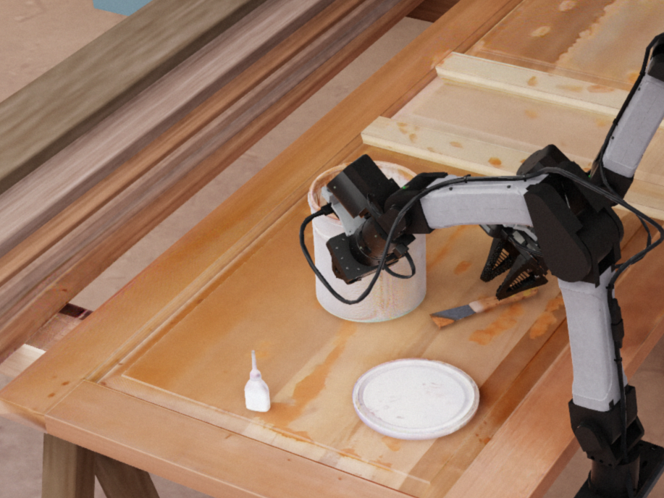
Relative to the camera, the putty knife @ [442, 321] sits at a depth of two hundred seventy-one centimetres.
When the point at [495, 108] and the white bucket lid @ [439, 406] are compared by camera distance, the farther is the point at [495, 108].
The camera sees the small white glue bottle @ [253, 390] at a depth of two hundred fifty-four centimetres.
